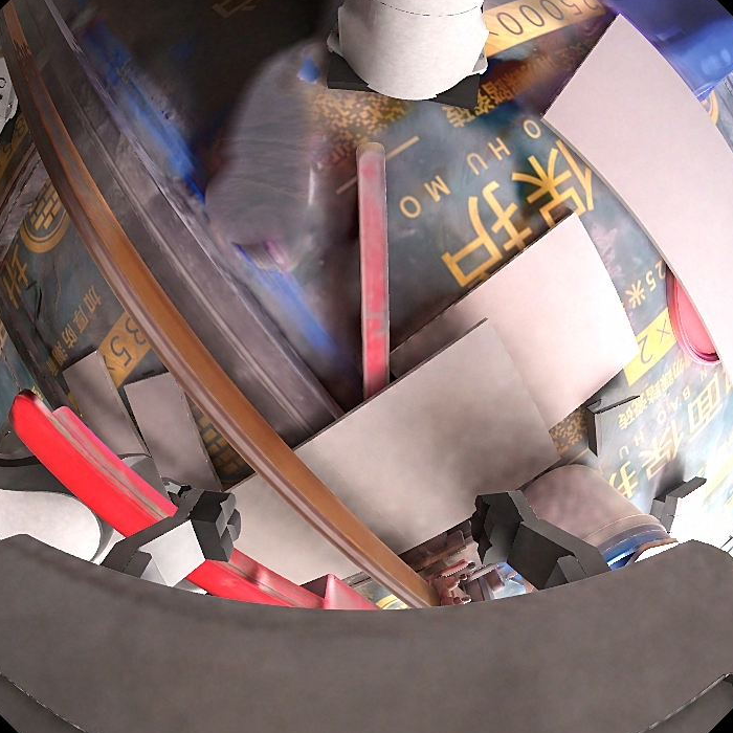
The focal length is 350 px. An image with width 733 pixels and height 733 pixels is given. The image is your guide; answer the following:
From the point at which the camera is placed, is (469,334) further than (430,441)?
No

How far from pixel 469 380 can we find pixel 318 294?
0.635ft

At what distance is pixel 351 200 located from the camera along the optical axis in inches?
14.03

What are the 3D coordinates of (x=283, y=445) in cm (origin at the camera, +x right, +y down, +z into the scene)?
(-7.7, 7.4, 31.3)

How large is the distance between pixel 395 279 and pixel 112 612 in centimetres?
37.8

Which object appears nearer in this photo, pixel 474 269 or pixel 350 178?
pixel 350 178

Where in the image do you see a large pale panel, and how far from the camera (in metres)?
(660, 136), 0.285 metres

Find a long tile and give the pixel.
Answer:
(447, 422)

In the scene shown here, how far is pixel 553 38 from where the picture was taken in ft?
0.899

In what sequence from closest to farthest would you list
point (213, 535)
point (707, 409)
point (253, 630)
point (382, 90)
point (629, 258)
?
point (253, 630), point (213, 535), point (382, 90), point (629, 258), point (707, 409)

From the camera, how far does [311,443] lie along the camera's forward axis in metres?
0.387

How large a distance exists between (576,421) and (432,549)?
281mm

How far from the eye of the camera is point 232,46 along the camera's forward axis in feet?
0.946

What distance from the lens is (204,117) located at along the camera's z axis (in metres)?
0.320

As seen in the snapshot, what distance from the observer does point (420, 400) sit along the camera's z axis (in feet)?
1.216

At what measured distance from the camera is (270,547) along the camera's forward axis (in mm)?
445

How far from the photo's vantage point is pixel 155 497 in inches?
5.98

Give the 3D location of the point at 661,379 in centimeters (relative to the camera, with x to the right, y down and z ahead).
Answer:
(47.1, 2.3, 41.8)

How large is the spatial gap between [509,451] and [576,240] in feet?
0.901
